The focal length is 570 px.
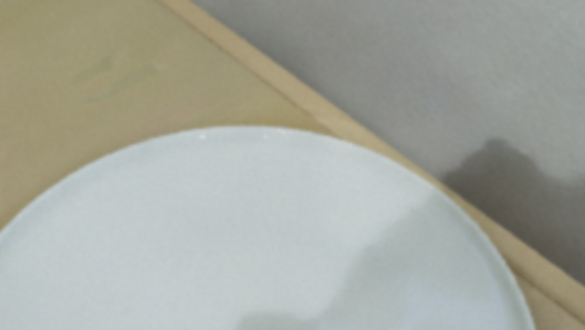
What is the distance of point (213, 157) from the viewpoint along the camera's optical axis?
327 millimetres

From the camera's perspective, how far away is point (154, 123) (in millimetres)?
368

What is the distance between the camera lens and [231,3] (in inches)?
24.35

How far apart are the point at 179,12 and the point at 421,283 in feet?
0.953

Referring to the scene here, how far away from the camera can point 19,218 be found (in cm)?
28.4

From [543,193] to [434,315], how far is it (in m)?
0.195

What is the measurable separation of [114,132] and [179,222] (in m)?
0.095

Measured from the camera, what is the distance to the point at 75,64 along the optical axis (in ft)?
1.340

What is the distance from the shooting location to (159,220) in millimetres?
299

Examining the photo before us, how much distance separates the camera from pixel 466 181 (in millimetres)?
468

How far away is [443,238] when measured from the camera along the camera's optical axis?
11.39 inches

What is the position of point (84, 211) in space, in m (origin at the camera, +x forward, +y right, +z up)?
(0.297, -0.110, -0.026)

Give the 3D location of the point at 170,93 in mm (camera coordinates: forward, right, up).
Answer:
(389, -82, 44)

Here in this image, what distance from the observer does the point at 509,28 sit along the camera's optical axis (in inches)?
15.08

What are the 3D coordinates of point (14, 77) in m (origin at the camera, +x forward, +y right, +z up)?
(0.396, -0.190, 0.056)
